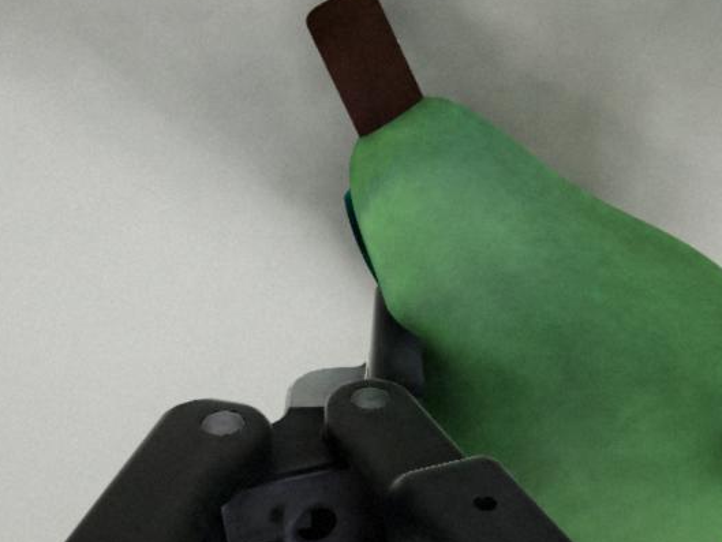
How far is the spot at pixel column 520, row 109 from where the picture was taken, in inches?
around 7.2 in
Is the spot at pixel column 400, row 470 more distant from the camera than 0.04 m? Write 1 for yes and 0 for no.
1
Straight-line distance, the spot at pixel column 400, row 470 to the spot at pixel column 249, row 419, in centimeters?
around 2.1 cm
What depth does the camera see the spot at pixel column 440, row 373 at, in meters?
around 0.143 m
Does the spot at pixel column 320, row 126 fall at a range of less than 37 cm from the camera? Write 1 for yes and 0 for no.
1
